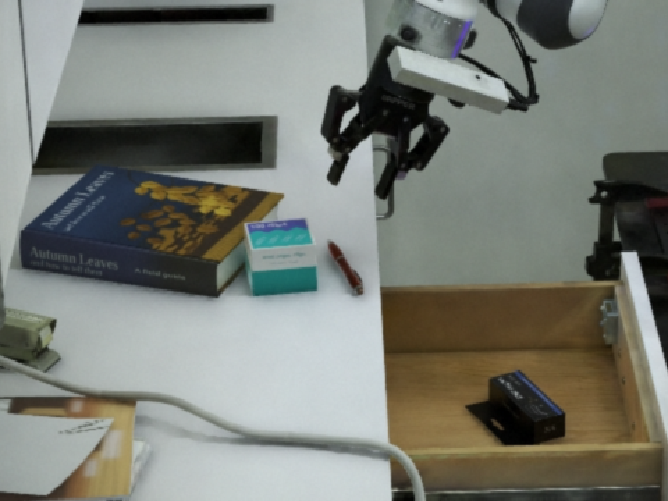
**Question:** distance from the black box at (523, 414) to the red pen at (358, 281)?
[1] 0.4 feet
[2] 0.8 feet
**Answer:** 2

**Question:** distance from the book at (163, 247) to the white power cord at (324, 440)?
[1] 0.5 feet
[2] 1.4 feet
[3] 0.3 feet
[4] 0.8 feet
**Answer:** 2

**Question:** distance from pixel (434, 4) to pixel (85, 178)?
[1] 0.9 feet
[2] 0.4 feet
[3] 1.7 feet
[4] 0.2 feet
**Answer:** 3

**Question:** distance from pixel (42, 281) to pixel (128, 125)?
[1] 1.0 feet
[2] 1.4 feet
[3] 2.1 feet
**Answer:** 2

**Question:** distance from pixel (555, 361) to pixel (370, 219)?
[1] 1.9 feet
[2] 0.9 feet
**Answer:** 2

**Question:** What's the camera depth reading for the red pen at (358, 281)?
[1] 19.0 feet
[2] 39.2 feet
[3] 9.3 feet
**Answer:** 3

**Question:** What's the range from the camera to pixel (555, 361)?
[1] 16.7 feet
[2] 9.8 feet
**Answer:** 2

